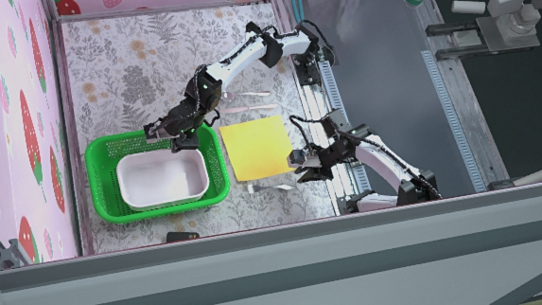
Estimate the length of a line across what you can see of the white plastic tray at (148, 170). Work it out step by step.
True span ≈ 24.6 cm
Edge pixels: (119, 186), (206, 169)
Span in pixels = sqrt((206 - 119)^2 + (186 - 169)^2) = 89 px
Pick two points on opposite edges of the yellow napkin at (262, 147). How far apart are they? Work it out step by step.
True span ≈ 20.0 cm
Edge pixels: (228, 155), (290, 141)
Span in pixels = sqrt((290 - 228)^2 + (155 - 141)^2) = 64 px
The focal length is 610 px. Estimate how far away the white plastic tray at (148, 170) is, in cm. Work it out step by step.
Depth = focal length * true span / span in pixels = 610 * 24.6 / 89 = 168.6 cm
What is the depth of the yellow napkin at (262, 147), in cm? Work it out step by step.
Depth = focal length * true span / span in pixels = 610 * 20.0 / 64 = 190.6 cm
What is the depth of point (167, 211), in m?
1.656
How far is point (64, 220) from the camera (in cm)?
156.6
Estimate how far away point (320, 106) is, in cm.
197.4
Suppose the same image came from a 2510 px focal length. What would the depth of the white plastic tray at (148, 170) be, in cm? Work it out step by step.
Depth = focal length * true span / span in pixels = 2510 * 24.6 / 89 = 693.8 cm
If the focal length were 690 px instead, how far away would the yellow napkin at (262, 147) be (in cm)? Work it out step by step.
Depth = focal length * true span / span in pixels = 690 * 20.0 / 64 = 215.6 cm
